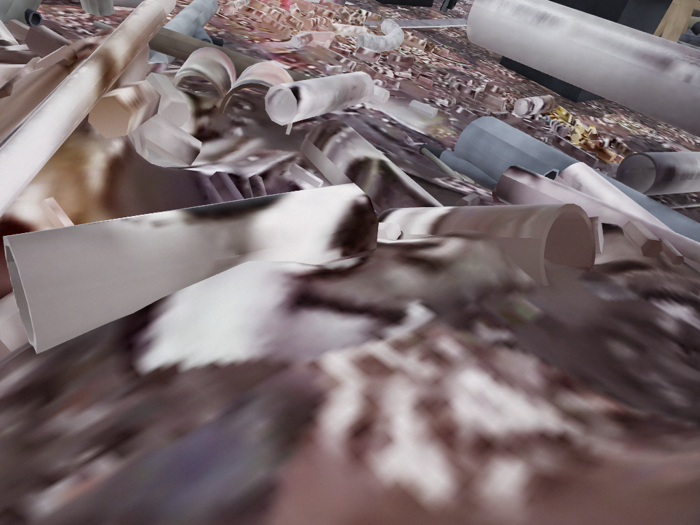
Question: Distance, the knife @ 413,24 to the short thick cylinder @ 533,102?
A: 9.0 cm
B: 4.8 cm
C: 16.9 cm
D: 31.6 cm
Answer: D

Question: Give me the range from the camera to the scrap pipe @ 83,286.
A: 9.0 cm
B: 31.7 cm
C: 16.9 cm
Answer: A

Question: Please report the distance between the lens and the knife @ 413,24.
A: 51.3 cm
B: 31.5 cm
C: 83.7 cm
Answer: C

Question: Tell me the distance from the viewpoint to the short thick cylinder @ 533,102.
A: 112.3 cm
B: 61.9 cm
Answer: B

